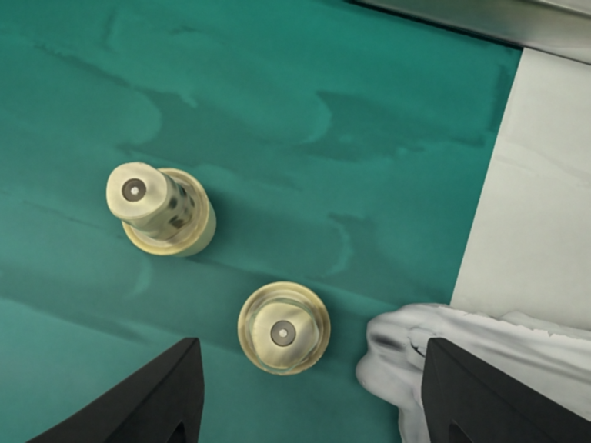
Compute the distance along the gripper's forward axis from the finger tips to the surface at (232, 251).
approx. 48 millimetres
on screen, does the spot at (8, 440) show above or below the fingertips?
below
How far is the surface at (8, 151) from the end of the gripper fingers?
approx. 114 millimetres
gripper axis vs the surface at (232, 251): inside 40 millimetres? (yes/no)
yes
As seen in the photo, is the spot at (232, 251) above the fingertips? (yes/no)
yes
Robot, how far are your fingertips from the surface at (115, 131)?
approx. 95 millimetres
